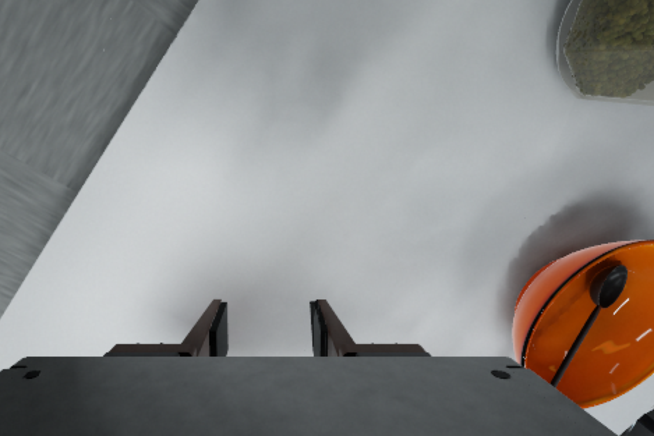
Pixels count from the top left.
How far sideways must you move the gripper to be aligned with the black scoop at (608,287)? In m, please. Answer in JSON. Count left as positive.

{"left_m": -0.373}

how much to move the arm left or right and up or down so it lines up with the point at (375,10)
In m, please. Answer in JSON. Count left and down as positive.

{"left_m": -0.081, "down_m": -0.201}

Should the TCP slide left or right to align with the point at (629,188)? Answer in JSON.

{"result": "right"}

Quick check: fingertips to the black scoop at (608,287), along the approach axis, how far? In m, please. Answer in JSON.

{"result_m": 0.221}

